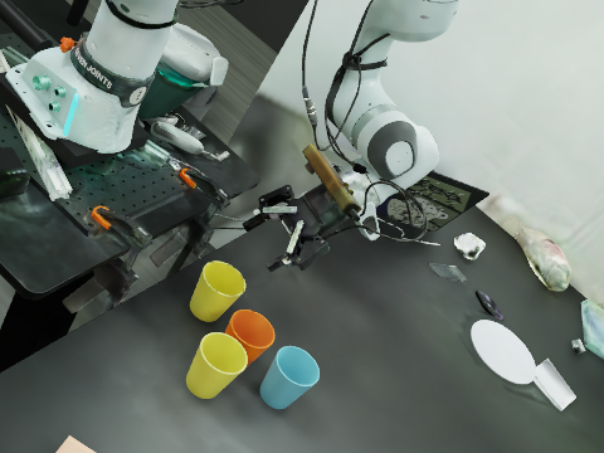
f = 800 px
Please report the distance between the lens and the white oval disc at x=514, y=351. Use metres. 1.75 m
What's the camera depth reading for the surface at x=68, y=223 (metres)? 1.22 m
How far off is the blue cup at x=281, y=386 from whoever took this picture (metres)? 1.25 m
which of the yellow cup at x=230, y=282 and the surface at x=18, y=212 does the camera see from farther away the yellow cup at x=230, y=282
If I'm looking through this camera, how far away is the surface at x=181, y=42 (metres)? 1.43 m
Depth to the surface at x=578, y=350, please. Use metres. 1.88 m
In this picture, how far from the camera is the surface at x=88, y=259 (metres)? 1.19 m
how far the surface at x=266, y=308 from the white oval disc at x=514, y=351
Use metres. 0.62 m
